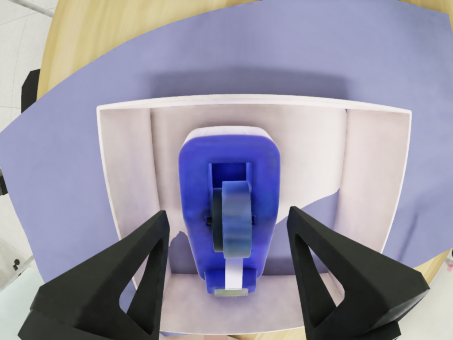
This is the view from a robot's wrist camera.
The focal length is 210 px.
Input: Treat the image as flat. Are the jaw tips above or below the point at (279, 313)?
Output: Above.
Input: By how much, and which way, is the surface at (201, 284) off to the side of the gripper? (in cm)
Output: Left: 2.2 cm.
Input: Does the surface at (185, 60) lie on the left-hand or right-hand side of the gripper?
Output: Left.
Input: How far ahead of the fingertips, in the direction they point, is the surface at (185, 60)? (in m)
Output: Around 0.069 m.
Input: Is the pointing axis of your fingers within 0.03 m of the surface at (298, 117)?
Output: No.
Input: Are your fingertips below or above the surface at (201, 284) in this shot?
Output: Above.
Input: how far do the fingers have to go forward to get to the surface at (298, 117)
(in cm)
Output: Around 5.8 cm.
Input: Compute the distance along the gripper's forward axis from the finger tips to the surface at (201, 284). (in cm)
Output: Around 1.1 cm.
